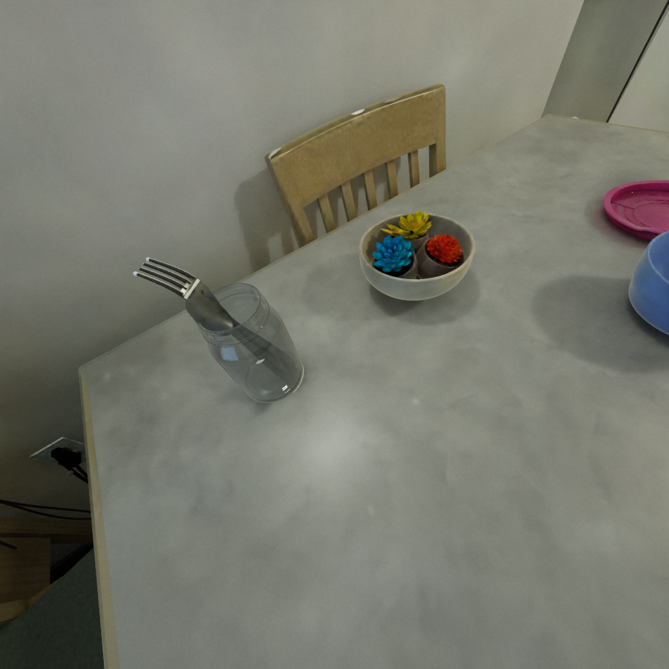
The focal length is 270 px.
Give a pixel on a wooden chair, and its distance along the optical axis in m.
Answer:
(320,160), 0.516 m

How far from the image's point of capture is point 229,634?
222 mm

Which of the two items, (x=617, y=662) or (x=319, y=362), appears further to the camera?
(x=319, y=362)

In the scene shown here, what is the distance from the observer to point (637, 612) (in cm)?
19.8

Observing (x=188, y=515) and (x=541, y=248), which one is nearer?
(x=188, y=515)

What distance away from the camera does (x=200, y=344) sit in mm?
415

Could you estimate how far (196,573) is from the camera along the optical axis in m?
0.249

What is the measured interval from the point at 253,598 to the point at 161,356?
32.5 cm

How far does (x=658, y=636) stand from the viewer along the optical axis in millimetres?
190

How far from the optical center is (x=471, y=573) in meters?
0.223

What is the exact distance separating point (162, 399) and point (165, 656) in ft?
0.804

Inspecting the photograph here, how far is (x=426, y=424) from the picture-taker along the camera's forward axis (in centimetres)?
29.8

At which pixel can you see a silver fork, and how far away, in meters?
(196,286), 0.254 meters

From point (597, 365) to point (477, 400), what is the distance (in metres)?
0.143

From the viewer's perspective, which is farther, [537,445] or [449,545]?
[537,445]

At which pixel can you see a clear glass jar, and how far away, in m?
(250, 353), 0.256 m

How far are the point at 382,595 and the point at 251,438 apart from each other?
189 millimetres

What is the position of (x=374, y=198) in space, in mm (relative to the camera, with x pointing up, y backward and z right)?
(311, -628, 92)

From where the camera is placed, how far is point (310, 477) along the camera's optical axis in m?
0.283

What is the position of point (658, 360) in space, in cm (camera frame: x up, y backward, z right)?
(-2.9, -30.3, 35.9)
